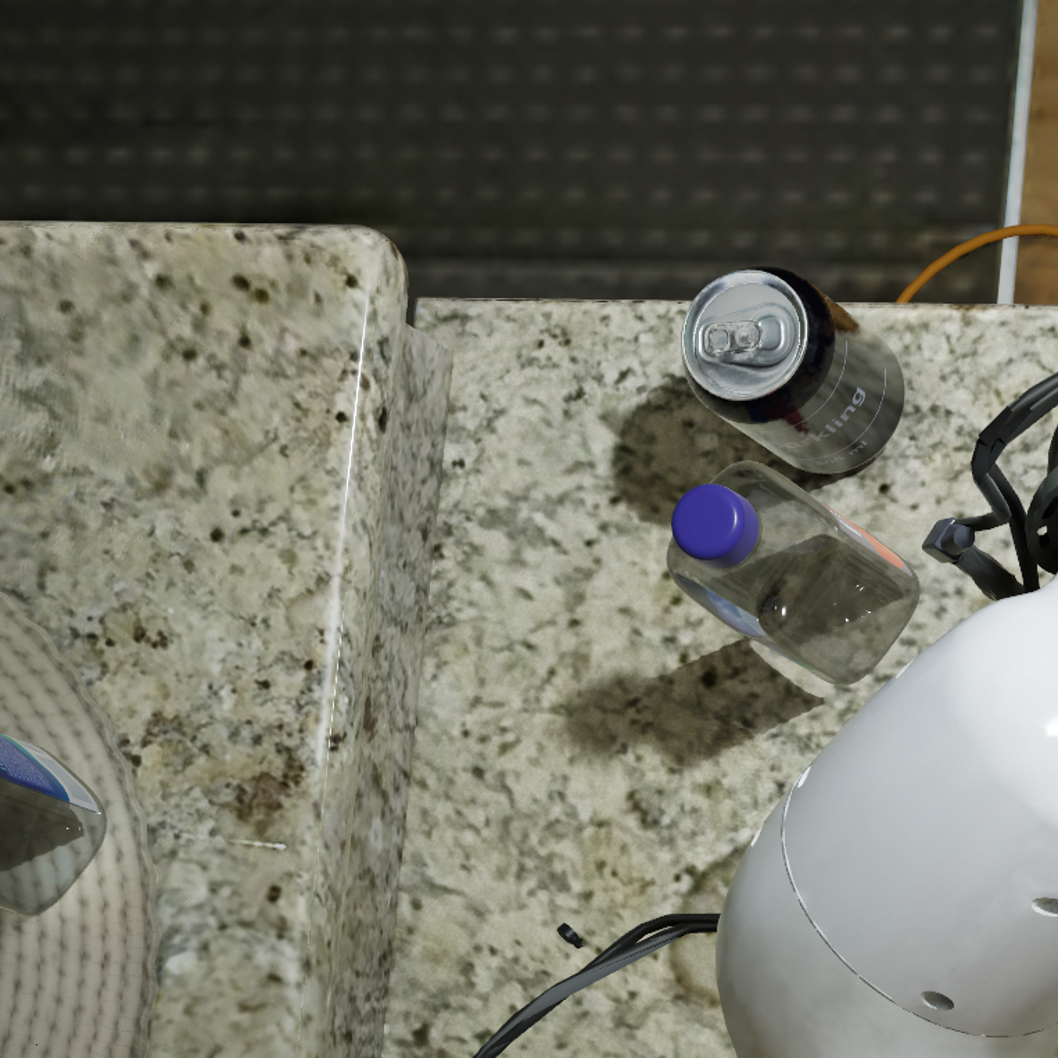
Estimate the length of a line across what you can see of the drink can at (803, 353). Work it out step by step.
Real span ≈ 6.5 cm
Edge pixels: (744, 432), (840, 305)
Span in the image = √((840 − 744)² + (432 − 305)²) = 159 px
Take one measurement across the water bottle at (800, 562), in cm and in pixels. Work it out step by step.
Real span ≈ 6.4 cm
Edge pixels: (750, 639), (835, 511)
Span in the image = √((835 − 750)² + (639 − 511)²) = 154 px
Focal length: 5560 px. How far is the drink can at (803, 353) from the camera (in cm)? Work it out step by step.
Depth = focal length × real span / span in the image = 5560 × 6.5 / 159 = 227.3 cm
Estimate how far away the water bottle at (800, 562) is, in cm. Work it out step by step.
Depth = focal length × real span / span in the image = 5560 × 6.4 / 154 = 231.1 cm
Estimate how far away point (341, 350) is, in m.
2.315
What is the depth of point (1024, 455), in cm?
233.0
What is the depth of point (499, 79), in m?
3.401
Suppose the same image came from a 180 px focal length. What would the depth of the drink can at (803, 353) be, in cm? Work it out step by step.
Depth = focal length × real span / span in the image = 180 × 6.5 / 159 = 7.4 cm
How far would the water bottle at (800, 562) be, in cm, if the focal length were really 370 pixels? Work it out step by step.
Depth = focal length × real span / span in the image = 370 × 6.4 / 154 = 15.4 cm
